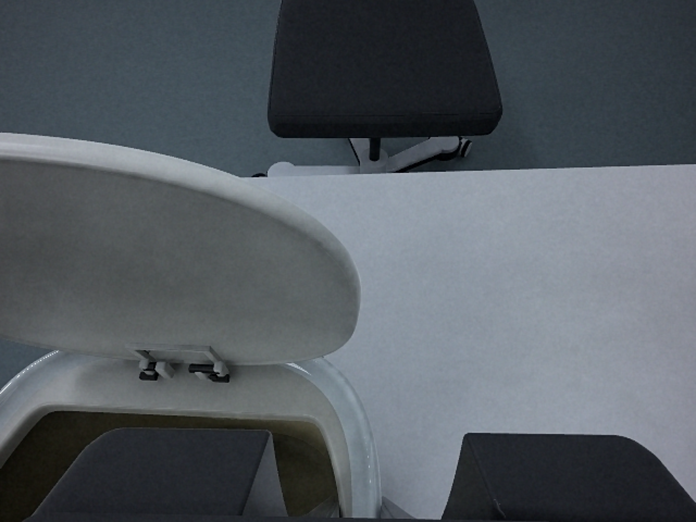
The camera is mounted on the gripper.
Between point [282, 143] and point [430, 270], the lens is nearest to point [430, 270].
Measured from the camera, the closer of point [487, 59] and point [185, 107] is point [487, 59].
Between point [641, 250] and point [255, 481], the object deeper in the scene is point [641, 250].
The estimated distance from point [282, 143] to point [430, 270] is 112.7 centimetres.
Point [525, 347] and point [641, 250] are 13.6 centimetres apart.
